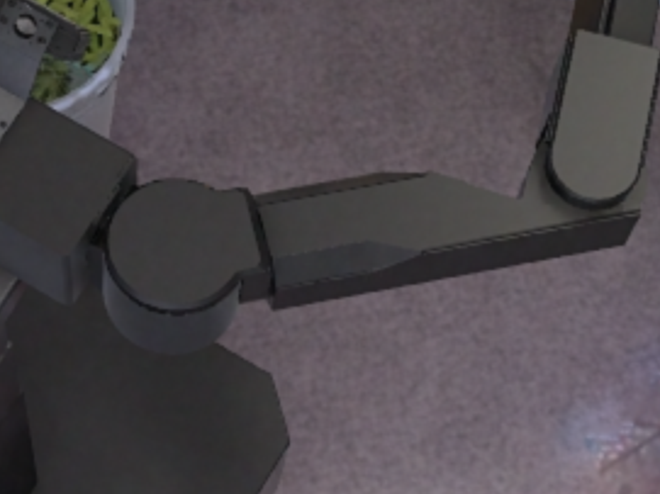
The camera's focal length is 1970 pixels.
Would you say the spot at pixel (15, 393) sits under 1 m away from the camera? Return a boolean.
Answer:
false
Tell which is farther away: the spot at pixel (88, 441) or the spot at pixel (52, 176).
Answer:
spot at pixel (88, 441)
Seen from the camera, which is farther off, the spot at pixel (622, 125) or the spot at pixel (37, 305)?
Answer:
spot at pixel (37, 305)
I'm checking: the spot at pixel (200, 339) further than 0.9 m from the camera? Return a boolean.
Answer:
true
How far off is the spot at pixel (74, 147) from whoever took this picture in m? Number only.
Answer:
1.65
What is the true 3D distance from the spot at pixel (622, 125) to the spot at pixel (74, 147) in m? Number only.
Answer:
0.47
